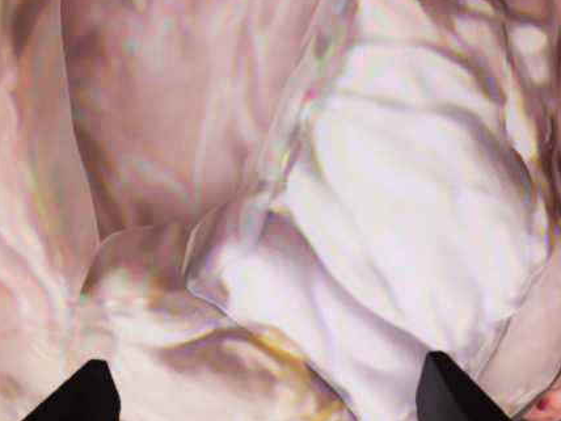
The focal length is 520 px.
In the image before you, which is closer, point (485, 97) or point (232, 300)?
point (485, 97)

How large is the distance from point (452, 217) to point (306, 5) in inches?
2.67

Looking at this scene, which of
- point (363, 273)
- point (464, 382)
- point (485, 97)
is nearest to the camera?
point (464, 382)

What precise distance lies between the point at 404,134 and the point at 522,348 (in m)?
0.111

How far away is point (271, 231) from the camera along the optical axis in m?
0.138

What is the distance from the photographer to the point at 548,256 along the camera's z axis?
13.1 centimetres

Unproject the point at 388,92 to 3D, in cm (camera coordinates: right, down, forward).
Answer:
(2.6, -2.8, 12.0)

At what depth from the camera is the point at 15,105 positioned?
0.333 ft

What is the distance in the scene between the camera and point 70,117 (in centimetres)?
13.1

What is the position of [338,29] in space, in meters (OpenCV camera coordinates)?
(0.013, -0.041, 0.111)

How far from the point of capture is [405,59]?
11.5 centimetres

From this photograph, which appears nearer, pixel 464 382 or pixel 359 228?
pixel 464 382

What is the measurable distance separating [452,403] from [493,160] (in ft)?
0.227

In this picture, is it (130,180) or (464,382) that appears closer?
(464,382)

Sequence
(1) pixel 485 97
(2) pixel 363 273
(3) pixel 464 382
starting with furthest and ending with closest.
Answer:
1. (2) pixel 363 273
2. (1) pixel 485 97
3. (3) pixel 464 382

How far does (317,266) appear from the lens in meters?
0.142

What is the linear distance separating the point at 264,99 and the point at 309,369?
81 millimetres

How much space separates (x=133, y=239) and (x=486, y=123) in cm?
10.2

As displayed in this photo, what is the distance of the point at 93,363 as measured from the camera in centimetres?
8.7

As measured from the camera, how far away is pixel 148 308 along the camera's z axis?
0.134 m

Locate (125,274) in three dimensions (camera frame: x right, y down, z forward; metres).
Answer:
(-0.042, 0.017, 0.134)

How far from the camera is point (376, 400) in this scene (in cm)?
15.5

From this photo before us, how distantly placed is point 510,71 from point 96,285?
0.393 feet
